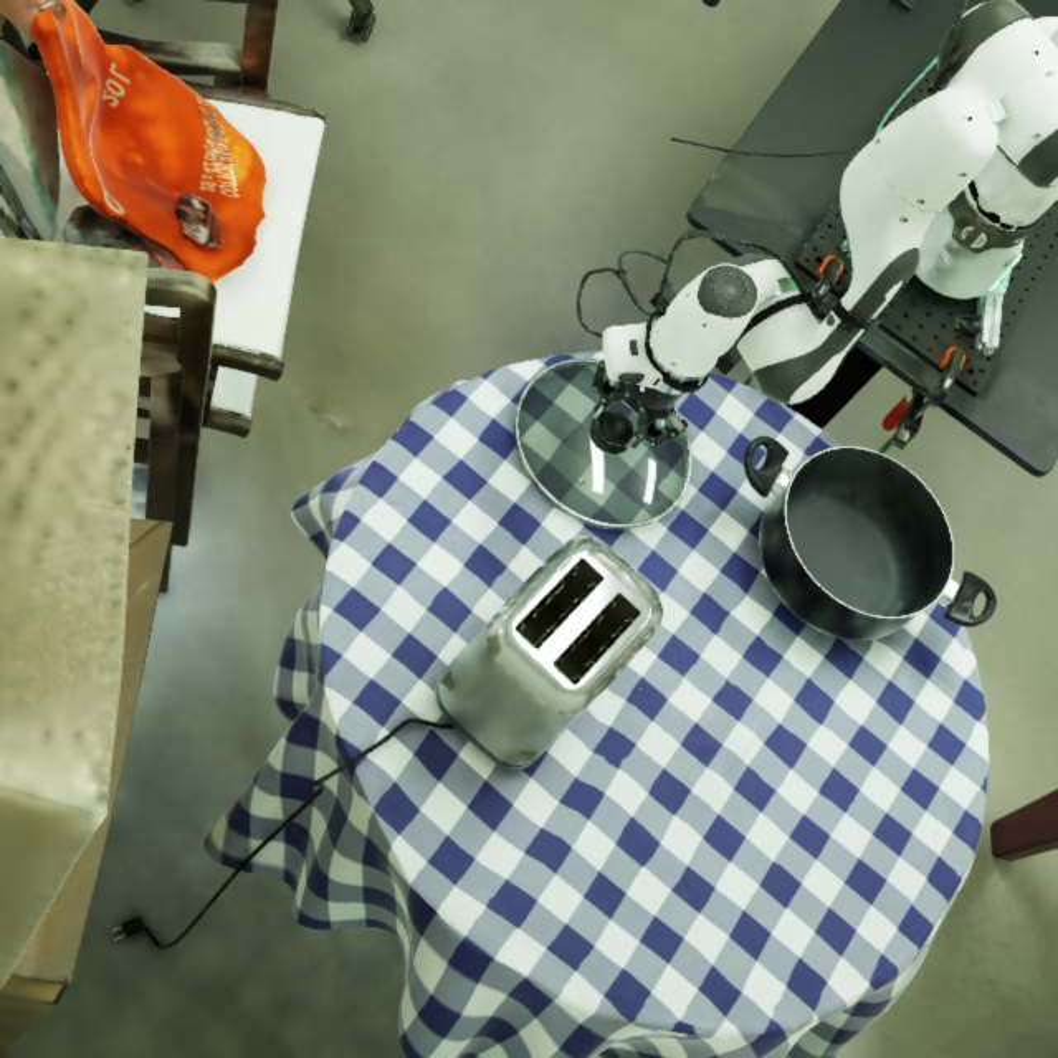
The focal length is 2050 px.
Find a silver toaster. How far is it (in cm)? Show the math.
Pixel: (516, 660)
Opposite edges: (466, 738), (632, 565)
Size in the image = √((632 - 466)² + (738 - 565)²) = 240 px
Actual size ≈ 27.9 cm
Depth = focal length × actual size / size in the image = 2050 × 27.9 / 240 = 238.3 cm
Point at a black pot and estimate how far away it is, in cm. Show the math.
Pixel: (855, 508)
Opposite edges: (859, 448), (883, 636)
Size in the image = √((883 - 859)² + (636 - 448)²) = 190 px
Actual size ≈ 25.3 cm
Depth = focal length × actual size / size in the image = 2050 × 25.3 / 190 = 273.0 cm
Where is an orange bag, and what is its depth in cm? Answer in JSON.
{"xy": [204, 185], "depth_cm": 279.9}
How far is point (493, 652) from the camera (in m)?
2.271
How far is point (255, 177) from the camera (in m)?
2.811
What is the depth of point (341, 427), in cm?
341.4
